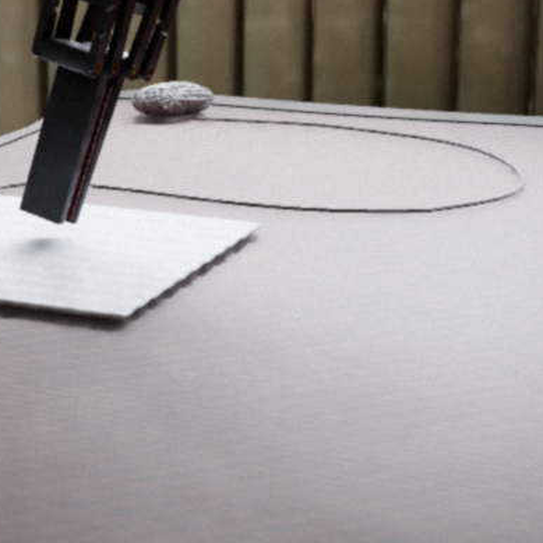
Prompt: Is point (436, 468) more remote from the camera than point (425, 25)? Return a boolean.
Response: false

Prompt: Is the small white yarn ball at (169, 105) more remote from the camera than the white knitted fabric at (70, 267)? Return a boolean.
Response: true

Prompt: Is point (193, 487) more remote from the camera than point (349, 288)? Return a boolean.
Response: false

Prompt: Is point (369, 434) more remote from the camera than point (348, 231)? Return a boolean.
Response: false

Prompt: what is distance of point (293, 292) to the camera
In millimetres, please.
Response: 828 millimetres

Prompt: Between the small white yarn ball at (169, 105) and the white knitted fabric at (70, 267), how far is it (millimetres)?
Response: 357 millimetres

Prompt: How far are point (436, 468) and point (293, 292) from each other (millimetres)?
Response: 209 millimetres

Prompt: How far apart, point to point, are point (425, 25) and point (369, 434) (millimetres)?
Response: 753 millimetres

